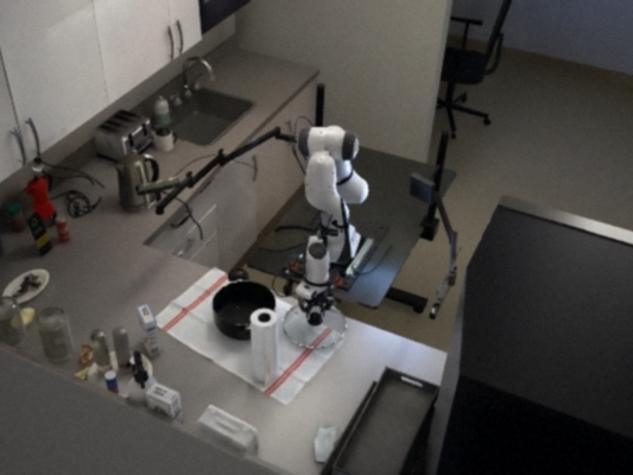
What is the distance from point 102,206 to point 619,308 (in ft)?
7.75

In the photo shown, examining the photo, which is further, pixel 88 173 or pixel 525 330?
pixel 88 173

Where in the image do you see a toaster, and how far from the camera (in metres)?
[116,137], 3.653 metres

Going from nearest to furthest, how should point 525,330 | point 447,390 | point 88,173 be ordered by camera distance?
point 525,330 → point 447,390 → point 88,173

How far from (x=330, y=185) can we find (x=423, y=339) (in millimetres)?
1732

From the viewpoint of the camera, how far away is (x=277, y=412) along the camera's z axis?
2635 millimetres

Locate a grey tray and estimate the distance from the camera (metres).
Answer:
[404, 423], 2.523 metres

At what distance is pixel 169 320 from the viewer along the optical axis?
116.17 inches

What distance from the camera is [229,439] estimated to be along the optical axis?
7.900 ft

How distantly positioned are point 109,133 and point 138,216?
1.652 ft

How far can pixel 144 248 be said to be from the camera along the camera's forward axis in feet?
10.75

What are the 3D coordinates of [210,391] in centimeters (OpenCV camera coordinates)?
(-37.6, 54.8, 269.4)

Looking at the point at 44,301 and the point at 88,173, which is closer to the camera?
the point at 44,301

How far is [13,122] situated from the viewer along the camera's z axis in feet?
9.10

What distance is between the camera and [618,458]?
5.595 feet

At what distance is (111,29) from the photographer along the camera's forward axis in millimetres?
3121

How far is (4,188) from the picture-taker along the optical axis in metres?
3.30

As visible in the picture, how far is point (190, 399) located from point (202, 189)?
131.1cm

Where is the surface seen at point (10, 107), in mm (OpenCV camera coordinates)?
(-1113, -472, 2733)
